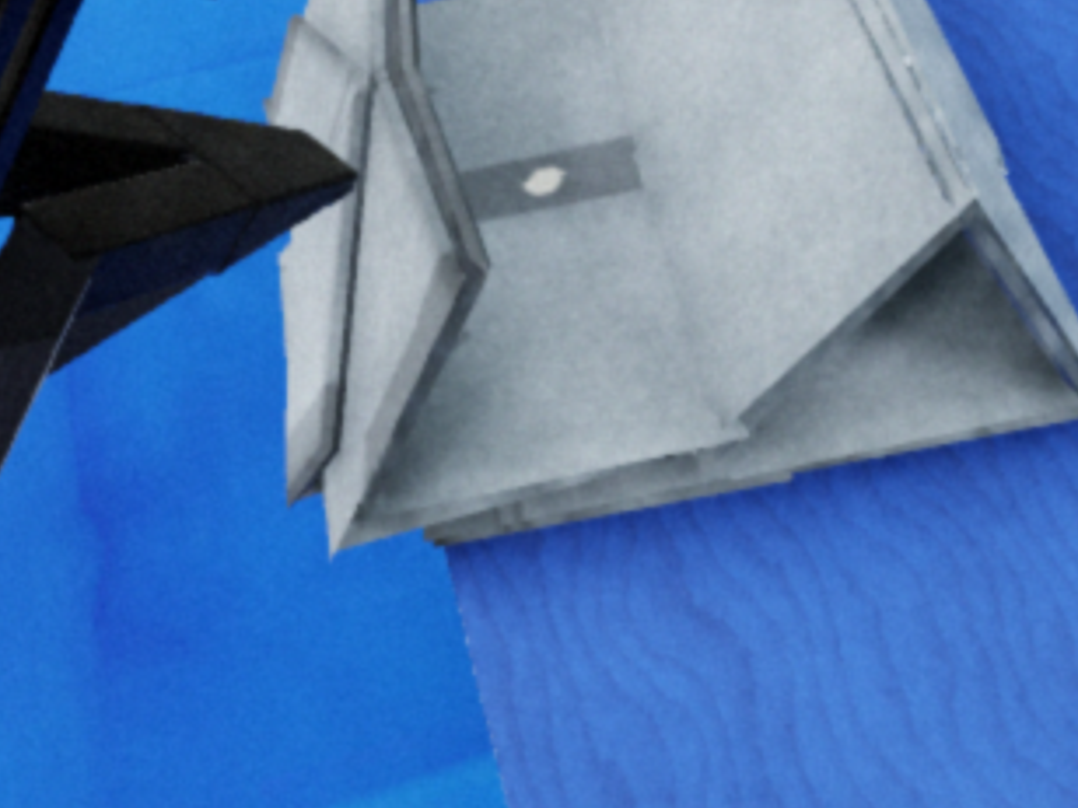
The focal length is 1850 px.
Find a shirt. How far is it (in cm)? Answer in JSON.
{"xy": [495, 320], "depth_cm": 38.5}
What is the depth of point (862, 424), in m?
0.37
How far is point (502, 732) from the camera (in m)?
0.34
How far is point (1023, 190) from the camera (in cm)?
43.6
